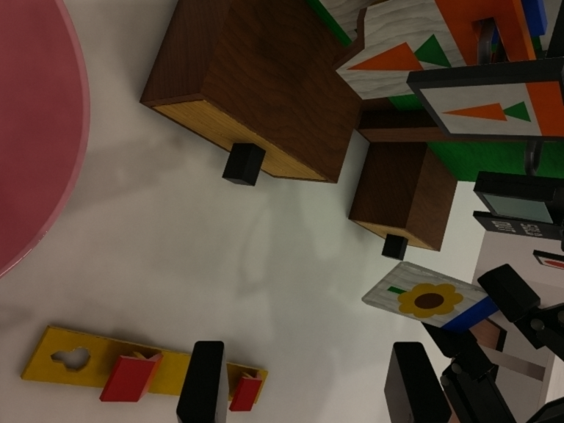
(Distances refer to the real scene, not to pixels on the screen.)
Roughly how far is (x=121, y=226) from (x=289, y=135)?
0.375ft

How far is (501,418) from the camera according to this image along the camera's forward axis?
162 millimetres

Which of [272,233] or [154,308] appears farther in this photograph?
[272,233]

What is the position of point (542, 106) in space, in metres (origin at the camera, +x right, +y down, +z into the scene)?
(0.071, -0.028, 0.102)

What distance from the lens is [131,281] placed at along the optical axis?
0.233 metres

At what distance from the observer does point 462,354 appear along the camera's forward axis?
16.7 cm

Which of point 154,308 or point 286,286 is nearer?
point 154,308

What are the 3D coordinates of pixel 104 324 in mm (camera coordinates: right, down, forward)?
(-106, 68, 225)

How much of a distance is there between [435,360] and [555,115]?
632 mm

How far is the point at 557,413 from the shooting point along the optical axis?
0.142 metres

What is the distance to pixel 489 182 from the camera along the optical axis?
166mm

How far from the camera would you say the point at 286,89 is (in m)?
0.216

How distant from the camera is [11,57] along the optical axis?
5.90 inches

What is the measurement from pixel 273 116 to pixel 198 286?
0.134 m

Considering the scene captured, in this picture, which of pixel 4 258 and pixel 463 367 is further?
pixel 463 367

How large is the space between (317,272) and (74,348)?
0.220m

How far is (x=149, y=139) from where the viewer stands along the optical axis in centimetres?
23.0
